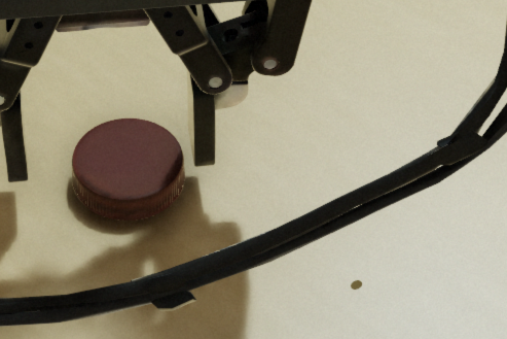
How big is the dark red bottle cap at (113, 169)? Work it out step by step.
Physical size ≈ 4.0 cm
Opposite edges: (72, 169), (185, 169)
Size in the image = 185 - 72 = 113 px
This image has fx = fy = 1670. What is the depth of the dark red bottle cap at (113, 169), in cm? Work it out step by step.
Depth = focal length · physical size / size in the image = 1670 · 4.0 / 113 = 59.1 cm
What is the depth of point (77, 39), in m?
0.657
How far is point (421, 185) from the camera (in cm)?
48.3
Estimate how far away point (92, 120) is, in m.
0.626
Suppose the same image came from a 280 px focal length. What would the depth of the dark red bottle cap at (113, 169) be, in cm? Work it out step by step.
Depth = focal length · physical size / size in the image = 280 · 4.0 / 113 = 9.9 cm
